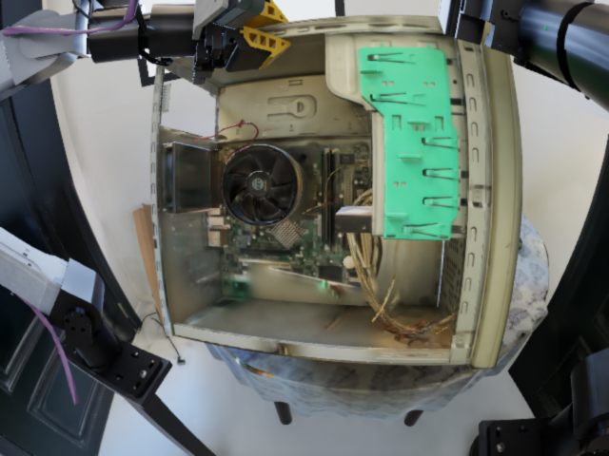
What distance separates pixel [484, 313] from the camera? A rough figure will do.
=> Its depth is about 10in.
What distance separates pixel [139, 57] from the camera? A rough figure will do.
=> Its depth is about 9in.
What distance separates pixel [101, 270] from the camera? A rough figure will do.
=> Its depth is about 40in.
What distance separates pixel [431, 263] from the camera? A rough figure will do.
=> Its depth is about 16in.
